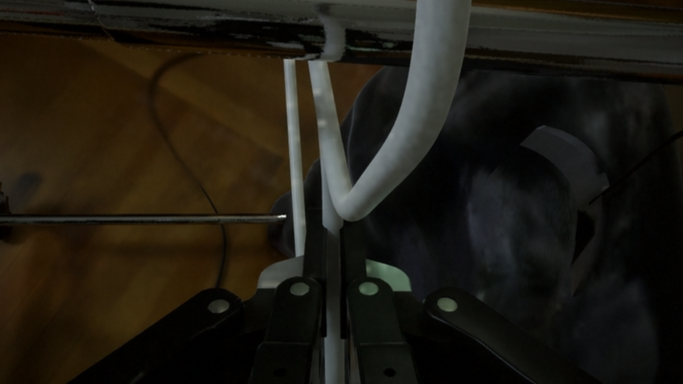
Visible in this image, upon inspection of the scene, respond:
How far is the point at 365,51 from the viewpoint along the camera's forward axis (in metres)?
0.140

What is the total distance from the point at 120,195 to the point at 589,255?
88.2 centimetres

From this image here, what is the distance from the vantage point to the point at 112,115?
3.271 ft

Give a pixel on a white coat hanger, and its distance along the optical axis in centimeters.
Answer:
(441,76), 6.7 centimeters

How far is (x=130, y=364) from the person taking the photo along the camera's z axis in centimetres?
11.3

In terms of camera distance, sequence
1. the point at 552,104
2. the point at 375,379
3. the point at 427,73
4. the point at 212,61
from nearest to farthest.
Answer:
the point at 427,73 → the point at 375,379 → the point at 552,104 → the point at 212,61

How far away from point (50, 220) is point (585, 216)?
2.654ft

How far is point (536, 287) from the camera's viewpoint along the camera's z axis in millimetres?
276

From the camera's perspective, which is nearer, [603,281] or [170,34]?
[170,34]

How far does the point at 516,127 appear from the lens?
313 millimetres

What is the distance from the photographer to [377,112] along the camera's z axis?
0.475m

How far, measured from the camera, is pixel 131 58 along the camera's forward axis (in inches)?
40.70

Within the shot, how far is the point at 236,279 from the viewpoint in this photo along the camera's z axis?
0.946 metres

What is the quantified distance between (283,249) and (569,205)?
72.2 cm

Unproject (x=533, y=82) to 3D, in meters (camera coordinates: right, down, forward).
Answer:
(0.100, -0.057, 0.280)

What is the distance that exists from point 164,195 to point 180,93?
0.205 metres

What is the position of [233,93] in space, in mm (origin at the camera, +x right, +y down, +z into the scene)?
(-211, -191, 1042)

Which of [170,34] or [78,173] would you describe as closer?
[170,34]
